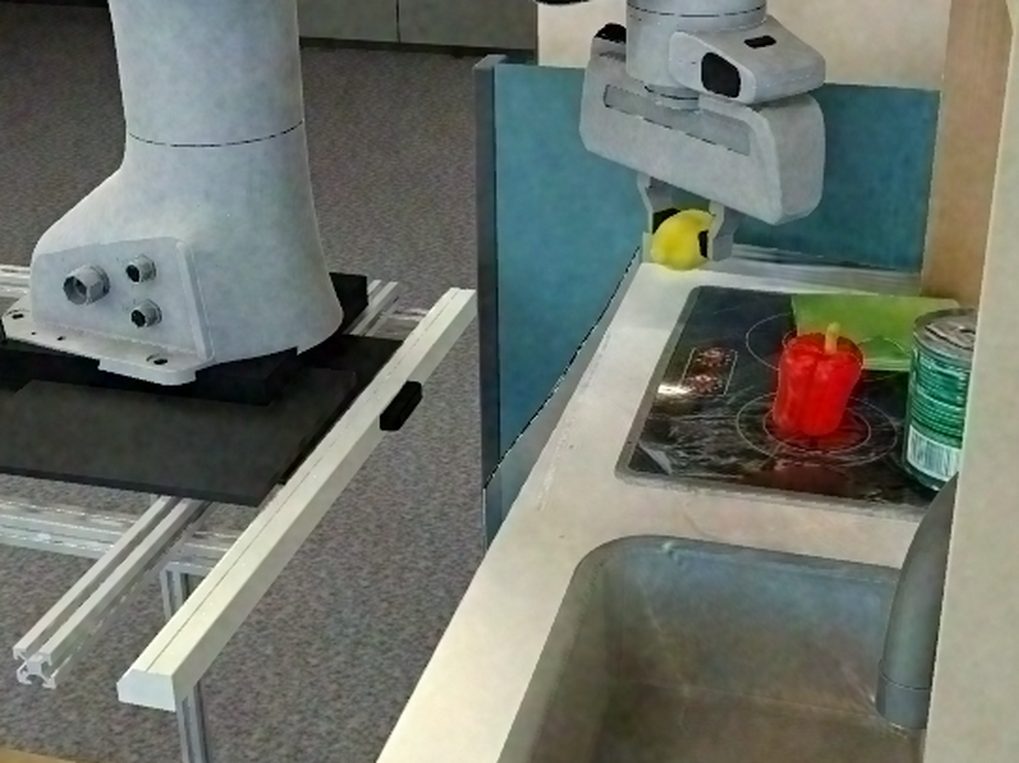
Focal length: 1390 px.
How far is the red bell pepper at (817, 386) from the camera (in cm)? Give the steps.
Real span ~ 5.9 cm
Endpoints: (810, 435), (826, 333)
Span in the image = sqrt((826 - 810)**2 + (435 - 333)**2) = 103 px
Depth = focal length * real span / span in the image = 1390 * 5.9 / 103 = 79.6 cm
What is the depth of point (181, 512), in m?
0.752
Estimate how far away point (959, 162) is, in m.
0.928
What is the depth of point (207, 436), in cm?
81.1
